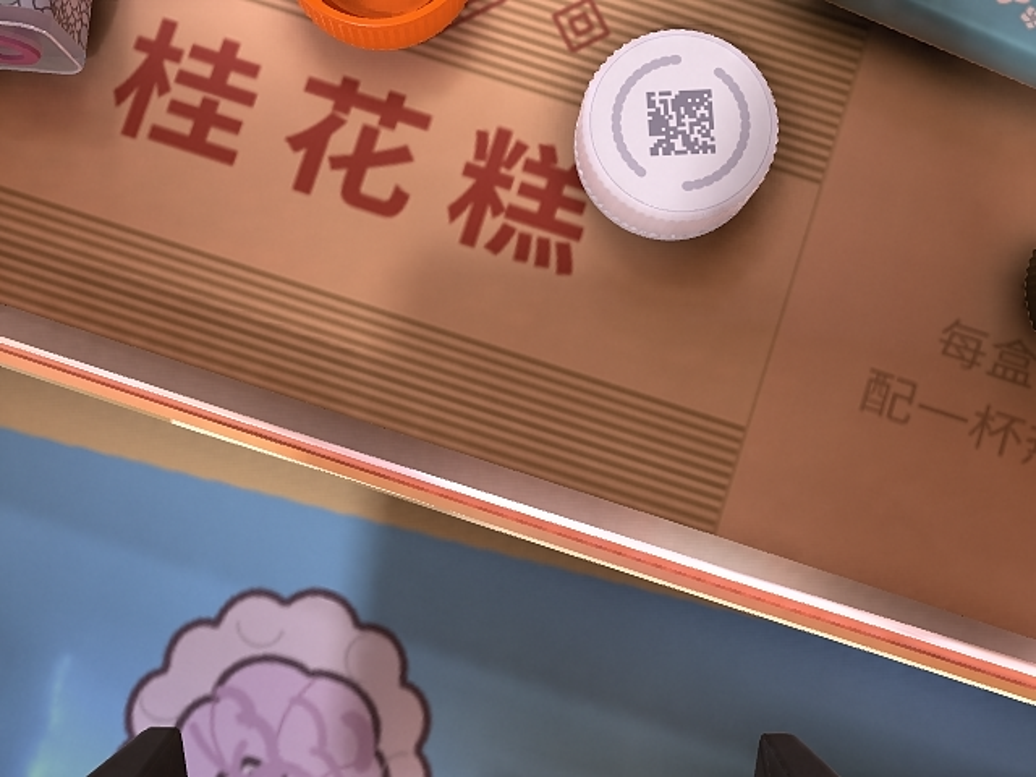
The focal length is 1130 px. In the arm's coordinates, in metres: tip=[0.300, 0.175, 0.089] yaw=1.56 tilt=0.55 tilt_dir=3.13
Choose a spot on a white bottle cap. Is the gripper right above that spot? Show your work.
White bottle cap: at (656, 161)
Spot straight below the gripper: (482, 667)
Offset right in the image ≈ 0.025 m
Offset up in the image ≈ 0.075 m
Image right, in the arm's axes = (cos(yaw), sin(yaw)) = (cos(1.56), sin(1.56)) = (0.011, 1.000)
Image up, in the arm's axes = (-sin(yaw), cos(yaw)) = (-1.000, 0.011)
Move = offset right · image right + offset up · image up = 0.025 · (0.011, 1.000) + 0.075 · (-1.000, 0.011) = (-0.075, 0.026) m
New position = tip + move = (0.300, 0.175) + (-0.075, 0.026) = (0.225, 0.201) m
Length of the move = √((-0.075)² + 0.026²) = 0.079 m
Lined up (within 0.02 m)? 0.079 ≥ 0.02, so no
